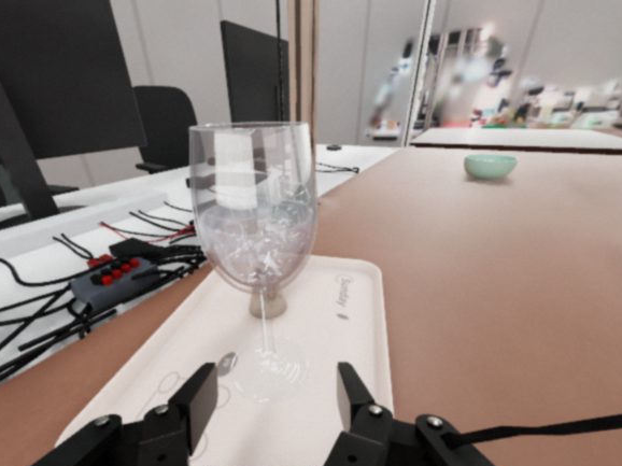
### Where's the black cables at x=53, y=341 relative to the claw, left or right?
left

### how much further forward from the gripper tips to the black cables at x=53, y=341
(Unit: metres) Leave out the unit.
0.110

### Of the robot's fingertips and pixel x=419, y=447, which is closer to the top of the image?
The robot's fingertips.

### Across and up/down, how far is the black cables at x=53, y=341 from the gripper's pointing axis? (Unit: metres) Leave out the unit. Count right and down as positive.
-0.231, 0.024

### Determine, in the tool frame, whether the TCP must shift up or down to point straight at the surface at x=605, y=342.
down

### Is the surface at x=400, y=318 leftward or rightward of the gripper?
right

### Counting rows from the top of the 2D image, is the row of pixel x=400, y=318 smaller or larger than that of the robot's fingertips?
Smaller.

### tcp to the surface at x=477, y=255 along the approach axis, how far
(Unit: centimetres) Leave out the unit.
28.1

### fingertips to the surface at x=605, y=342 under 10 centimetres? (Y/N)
N.

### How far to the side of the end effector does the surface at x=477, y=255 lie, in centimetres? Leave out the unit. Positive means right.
29.1

